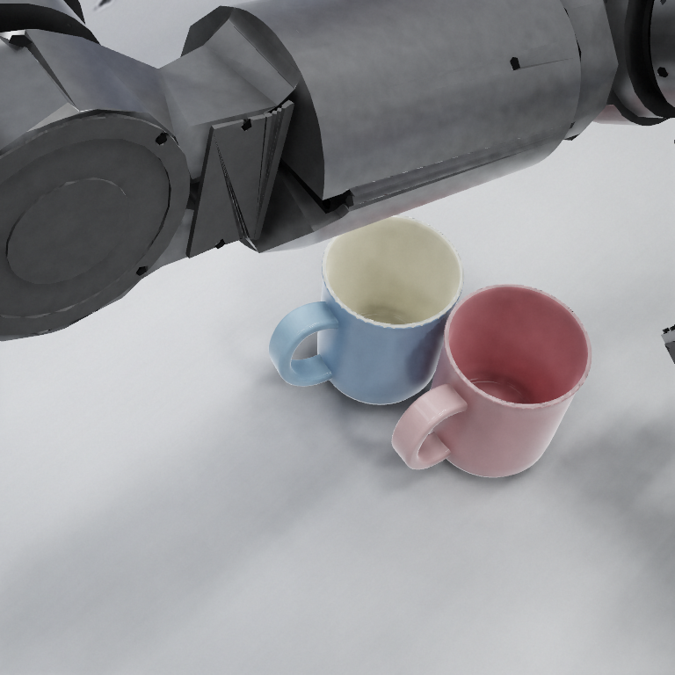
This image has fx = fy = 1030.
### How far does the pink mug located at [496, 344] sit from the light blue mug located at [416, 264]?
2.7 inches

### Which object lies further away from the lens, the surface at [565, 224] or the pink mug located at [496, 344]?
the surface at [565, 224]

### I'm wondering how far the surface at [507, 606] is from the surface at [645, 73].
12.4 inches

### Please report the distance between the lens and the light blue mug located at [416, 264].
24.7 inches

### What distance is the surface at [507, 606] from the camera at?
22.6 inches

